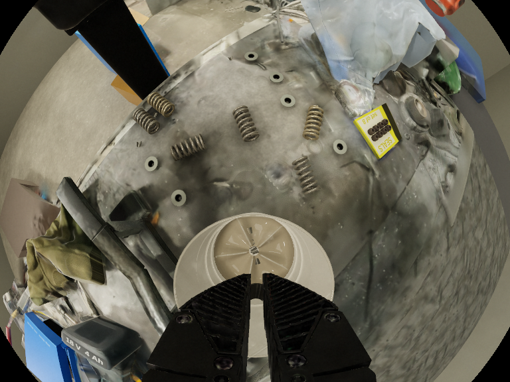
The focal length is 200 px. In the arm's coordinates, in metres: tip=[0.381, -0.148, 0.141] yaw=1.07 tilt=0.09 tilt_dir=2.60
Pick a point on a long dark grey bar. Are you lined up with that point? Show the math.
Long dark grey bar: pixel (100, 233)
Spot straight below the gripper: (255, 243)
Offset right in the image ≈ -0.172 m
Offset up in the image ≈ 0.016 m
Image right, in the arm's axes = (cos(yaw), sin(yaw)) = (cos(1.07), sin(1.07)) = (0.480, 0.877)
Image up, in the arm's axes = (-sin(yaw), cos(yaw)) = (-0.877, 0.480)
Move = offset right × image right + offset up × image up = -0.172 × (0.480, 0.877) + 0.016 × (-0.877, 0.480) = (-0.097, -0.143) m
Goal = tip + move = (0.381, -0.148) + (-0.097, -0.143) = (0.284, -0.291) m
Length of the move = √((-0.097)² + (-0.143)²) = 0.173 m
Lined up (within 0.02 m)? 0.173 ≥ 0.02, so no
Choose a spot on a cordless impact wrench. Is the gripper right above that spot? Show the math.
Cordless impact wrench: pixel (103, 349)
Spot straight below the gripper: (255, 243)
Offset right in the image ≈ -0.233 m
Offset up in the image ≈ -0.179 m
Image right, in the arm's axes = (cos(yaw), sin(yaw)) = (cos(1.07), sin(1.07)) = (0.480, 0.877)
Image up, in the arm's axes = (-sin(yaw), cos(yaw)) = (-0.877, 0.480)
Move = offset right × image right + offset up × image up = -0.233 × (0.480, 0.877) + (-0.179) × (-0.877, 0.480) = (0.045, -0.290) m
Goal = tip + move = (0.381, -0.148) + (0.045, -0.290) = (0.426, -0.438) m
Length of the move = √(0.045² + (-0.290)²) = 0.293 m
Lined up (within 0.02 m)? 0.293 ≥ 0.02, so no
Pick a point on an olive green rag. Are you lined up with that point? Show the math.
Olive green rag: pixel (74, 257)
Spot straight below the gripper: (255, 243)
Offset right in the image ≈ -0.296 m
Offset up in the image ≈ -0.041 m
Image right, in the arm's axes = (cos(yaw), sin(yaw)) = (cos(1.07), sin(1.07)) = (0.480, 0.877)
Image up, in the arm's axes = (-sin(yaw), cos(yaw)) = (-0.877, 0.480)
Move = offset right × image right + offset up × image up = -0.296 × (0.480, 0.877) + (-0.041) × (-0.877, 0.480) = (-0.106, -0.279) m
Goal = tip + move = (0.381, -0.148) + (-0.106, -0.279) = (0.275, -0.427) m
Length of the move = √((-0.106)² + (-0.279)²) = 0.298 m
Lined up (within 0.02 m)? 0.298 ≥ 0.02, so no
